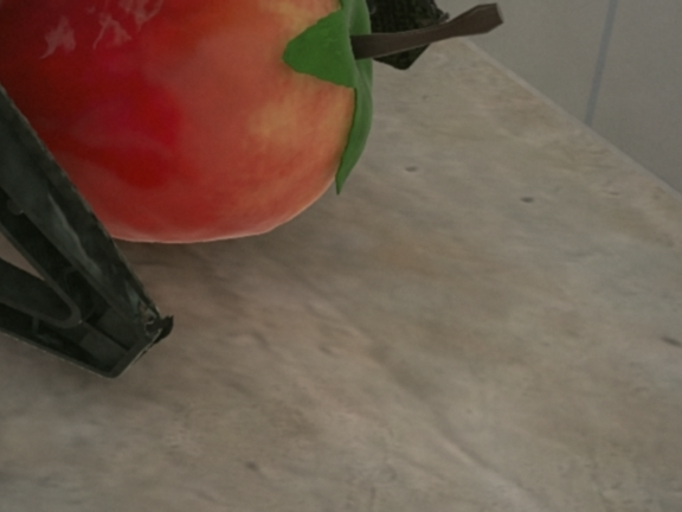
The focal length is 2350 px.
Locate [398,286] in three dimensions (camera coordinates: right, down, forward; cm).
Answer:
(1.0, 0.5, 41.4)

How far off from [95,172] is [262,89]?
0.104 feet

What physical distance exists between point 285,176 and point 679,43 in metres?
0.174

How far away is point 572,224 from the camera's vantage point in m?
0.441

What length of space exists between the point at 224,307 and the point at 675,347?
7.9cm

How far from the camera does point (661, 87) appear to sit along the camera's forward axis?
0.541 metres

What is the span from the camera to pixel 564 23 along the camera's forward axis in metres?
0.566

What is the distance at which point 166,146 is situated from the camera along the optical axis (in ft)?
1.246

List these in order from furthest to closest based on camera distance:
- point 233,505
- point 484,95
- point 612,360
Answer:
point 484,95 → point 612,360 → point 233,505

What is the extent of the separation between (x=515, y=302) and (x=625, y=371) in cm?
2.5

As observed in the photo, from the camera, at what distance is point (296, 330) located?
1.303 ft

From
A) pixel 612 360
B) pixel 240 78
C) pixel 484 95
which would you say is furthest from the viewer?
pixel 484 95

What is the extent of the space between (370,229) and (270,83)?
58mm

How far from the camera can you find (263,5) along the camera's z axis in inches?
14.98

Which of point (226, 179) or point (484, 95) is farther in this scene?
point (484, 95)

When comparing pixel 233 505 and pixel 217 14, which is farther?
pixel 217 14

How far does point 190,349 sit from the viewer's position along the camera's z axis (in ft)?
1.272

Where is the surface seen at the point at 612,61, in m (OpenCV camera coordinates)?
(0.064, -0.046, 0.554)

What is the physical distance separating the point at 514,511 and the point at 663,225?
10.1 centimetres

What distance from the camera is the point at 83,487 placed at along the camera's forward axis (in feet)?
1.155

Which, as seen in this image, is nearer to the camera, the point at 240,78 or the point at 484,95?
the point at 240,78

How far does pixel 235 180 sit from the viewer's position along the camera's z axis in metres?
0.382

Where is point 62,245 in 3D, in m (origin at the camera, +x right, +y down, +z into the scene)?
(-0.042, -0.002, 0.352)
